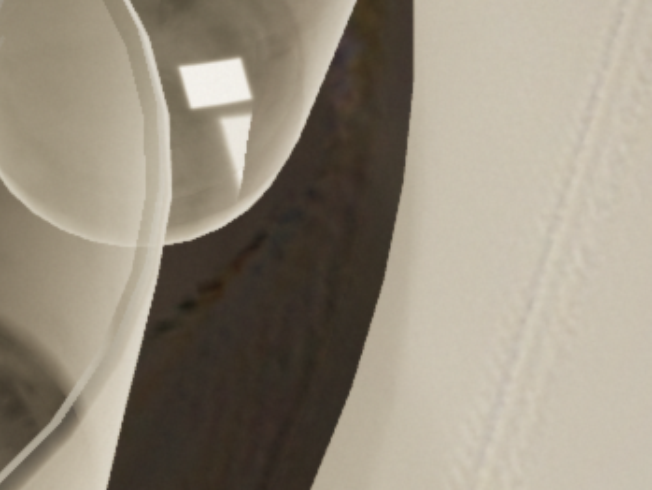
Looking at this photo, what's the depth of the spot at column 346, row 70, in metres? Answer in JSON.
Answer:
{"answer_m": 0.227}
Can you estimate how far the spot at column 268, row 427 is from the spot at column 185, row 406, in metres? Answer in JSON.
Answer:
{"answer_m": 0.016}
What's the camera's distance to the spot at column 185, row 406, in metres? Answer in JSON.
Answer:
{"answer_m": 0.213}
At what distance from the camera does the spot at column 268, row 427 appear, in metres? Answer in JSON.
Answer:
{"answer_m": 0.203}
